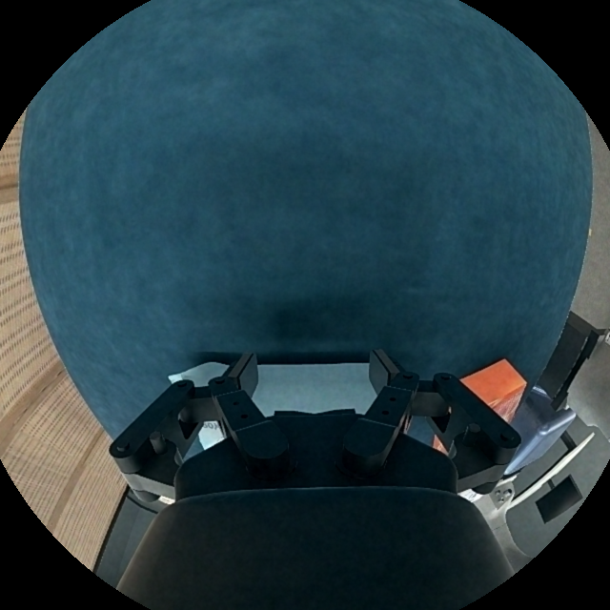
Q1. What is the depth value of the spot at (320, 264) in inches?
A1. 6.0 inches

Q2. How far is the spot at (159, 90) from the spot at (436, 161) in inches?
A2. 8.0 inches

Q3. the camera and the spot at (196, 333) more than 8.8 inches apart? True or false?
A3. false

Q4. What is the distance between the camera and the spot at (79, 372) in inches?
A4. 8.4 inches

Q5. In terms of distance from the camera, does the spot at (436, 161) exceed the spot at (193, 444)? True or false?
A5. false

